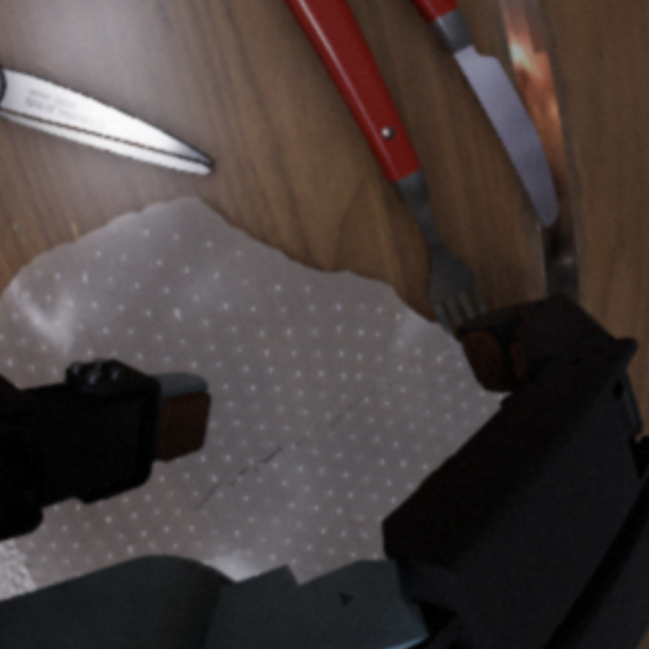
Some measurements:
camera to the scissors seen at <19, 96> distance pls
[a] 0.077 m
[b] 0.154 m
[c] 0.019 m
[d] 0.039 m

b

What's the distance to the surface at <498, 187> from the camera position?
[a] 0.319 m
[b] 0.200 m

b

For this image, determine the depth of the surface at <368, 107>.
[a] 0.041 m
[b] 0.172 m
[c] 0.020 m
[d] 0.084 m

b

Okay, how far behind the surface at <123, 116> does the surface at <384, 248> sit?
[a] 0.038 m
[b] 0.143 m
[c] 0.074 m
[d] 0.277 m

a

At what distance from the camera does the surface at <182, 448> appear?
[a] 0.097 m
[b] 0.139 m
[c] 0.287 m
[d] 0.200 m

b

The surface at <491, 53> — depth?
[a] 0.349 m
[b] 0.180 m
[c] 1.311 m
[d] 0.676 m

b

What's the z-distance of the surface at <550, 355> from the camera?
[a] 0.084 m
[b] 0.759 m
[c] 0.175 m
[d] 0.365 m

a

